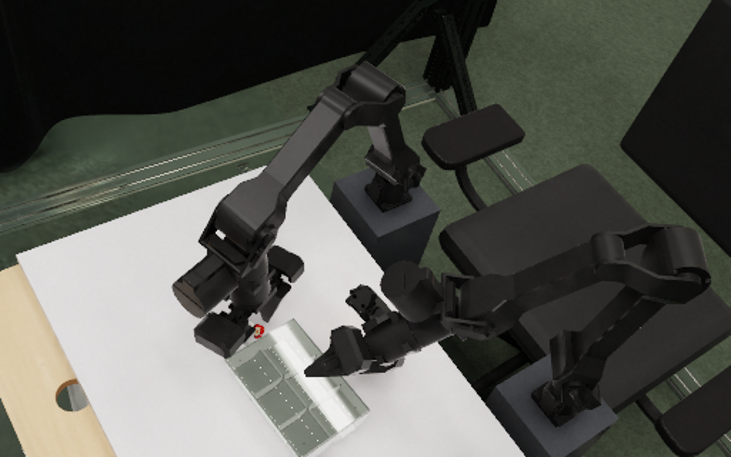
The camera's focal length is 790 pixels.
So how far away from us is the clear grey compartment box at pixel <330, 403> in this picture? Round it.
4 feet
What's the length of the vector from the surface at <713, 409> to the clear grey compartment box at pixel <330, 403>? Round it.
2 feet
What's the depth to the surface at <490, 282>? Round it.
3 feet
camera to the surface at <69, 403> distance pls
Round it.
6 feet
Find the depth of the surface at <711, 387>. Round it.
4 feet
